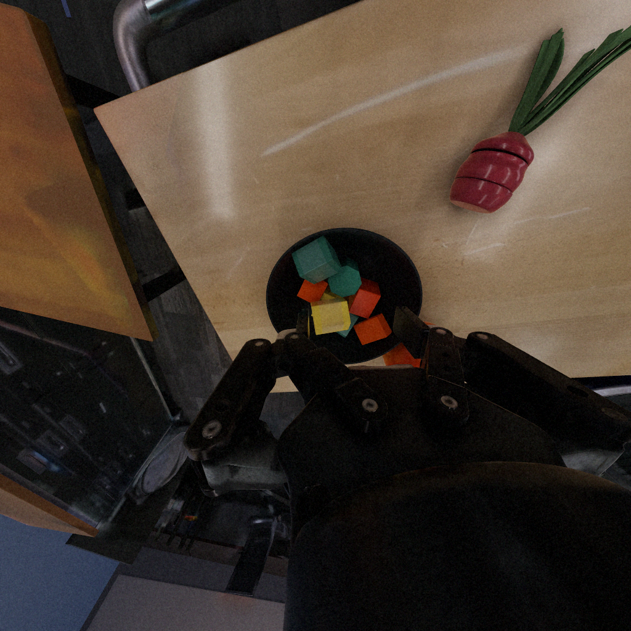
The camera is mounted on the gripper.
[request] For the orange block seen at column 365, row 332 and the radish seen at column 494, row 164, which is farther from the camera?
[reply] The orange block.
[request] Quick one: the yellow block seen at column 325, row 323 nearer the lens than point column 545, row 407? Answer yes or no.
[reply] No.
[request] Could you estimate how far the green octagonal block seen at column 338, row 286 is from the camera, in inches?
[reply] 9.4 inches.
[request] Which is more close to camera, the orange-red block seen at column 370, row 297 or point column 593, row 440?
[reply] Point column 593, row 440.
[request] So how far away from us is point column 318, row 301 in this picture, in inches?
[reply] 9.6 inches.
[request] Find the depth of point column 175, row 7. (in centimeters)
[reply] 17.9 centimeters.
